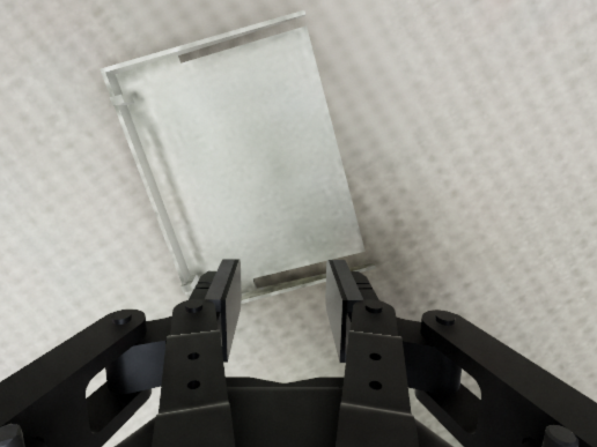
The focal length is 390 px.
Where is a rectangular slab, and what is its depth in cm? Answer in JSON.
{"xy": [251, 129], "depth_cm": 20.6}
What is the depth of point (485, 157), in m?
0.212
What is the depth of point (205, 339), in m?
0.088
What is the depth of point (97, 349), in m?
0.092
